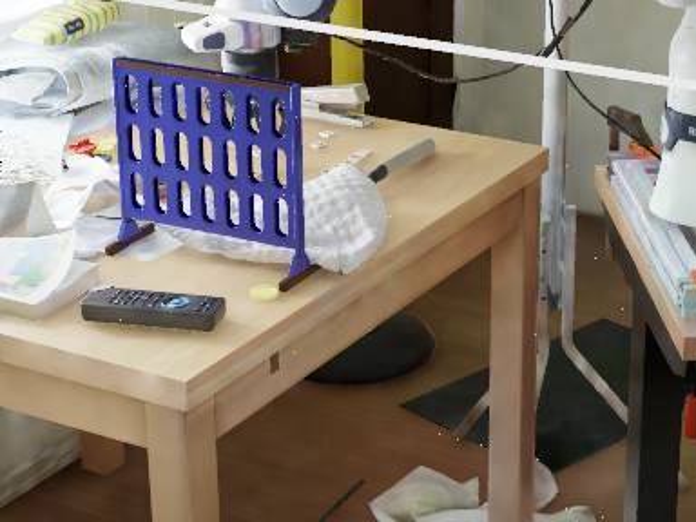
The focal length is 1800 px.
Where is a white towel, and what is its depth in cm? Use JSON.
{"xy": [352, 240], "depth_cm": 228.4}
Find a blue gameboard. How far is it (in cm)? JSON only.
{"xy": [196, 160], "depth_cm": 217.7}
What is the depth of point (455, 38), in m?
4.386
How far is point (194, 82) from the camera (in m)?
2.139
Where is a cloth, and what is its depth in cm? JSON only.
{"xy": [443, 488], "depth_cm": 313.1}
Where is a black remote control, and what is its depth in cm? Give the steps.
Position in the image: (183, 309)
Edges: (80, 301), (224, 314)
Span in the image = sqrt((224 - 80)^2 + (314 - 301)^2) = 145 px
Actual span: about 16.6 cm
Distance = focal length * actual span / span in the image = 1800 * 16.6 / 145 = 206.1 cm
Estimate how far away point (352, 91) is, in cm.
271.0
